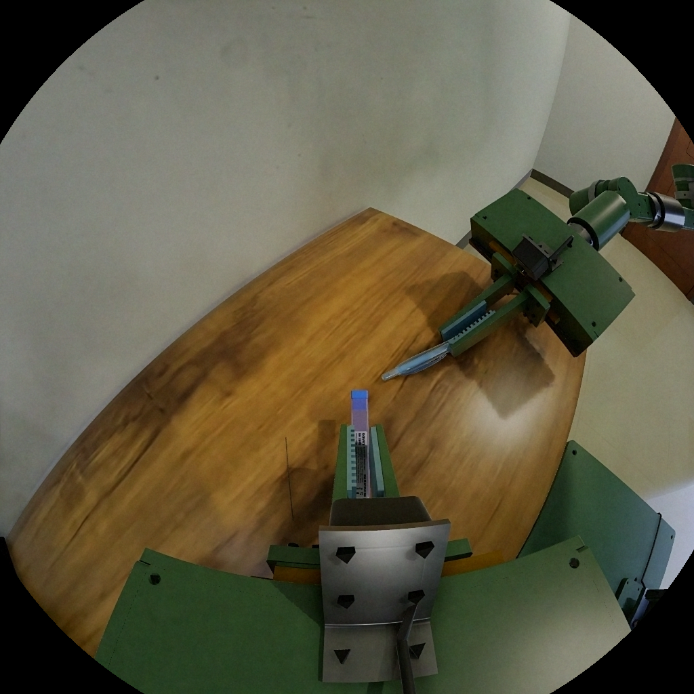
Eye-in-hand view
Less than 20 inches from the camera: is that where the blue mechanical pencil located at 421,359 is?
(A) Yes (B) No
A
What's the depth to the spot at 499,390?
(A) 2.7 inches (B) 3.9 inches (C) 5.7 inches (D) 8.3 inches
D
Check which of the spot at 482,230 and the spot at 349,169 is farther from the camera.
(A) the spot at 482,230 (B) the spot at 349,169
B
